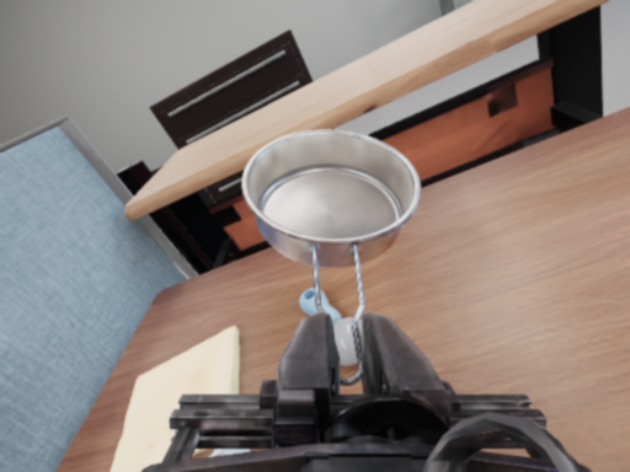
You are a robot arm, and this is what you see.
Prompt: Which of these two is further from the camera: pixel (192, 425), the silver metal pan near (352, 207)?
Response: the silver metal pan near (352, 207)

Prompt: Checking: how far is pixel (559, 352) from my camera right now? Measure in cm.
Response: 19.4 cm

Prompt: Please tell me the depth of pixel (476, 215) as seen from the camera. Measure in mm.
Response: 312 mm

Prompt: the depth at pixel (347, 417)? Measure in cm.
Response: 8.3 cm

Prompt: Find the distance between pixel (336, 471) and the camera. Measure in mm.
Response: 71 mm

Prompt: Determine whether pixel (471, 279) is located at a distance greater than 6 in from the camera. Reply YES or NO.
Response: YES

